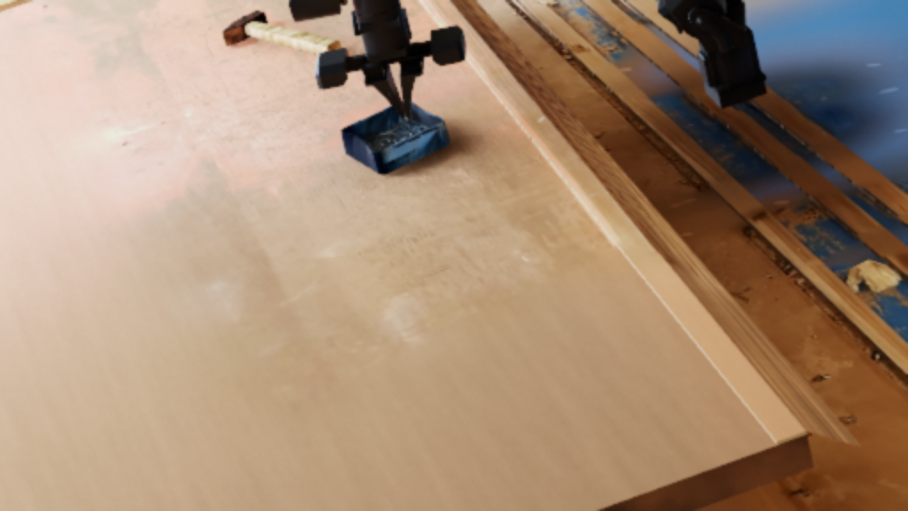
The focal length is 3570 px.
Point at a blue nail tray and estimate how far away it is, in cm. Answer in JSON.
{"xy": [403, 149], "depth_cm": 445.8}
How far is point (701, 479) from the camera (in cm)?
366.9
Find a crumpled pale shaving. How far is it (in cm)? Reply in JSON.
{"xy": [857, 275], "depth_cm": 454.3}
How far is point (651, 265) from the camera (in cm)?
407.6
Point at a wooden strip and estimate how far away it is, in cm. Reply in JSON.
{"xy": [887, 240], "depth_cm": 463.0}
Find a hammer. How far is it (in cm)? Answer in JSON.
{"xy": [270, 34], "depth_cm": 489.1}
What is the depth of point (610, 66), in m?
5.279
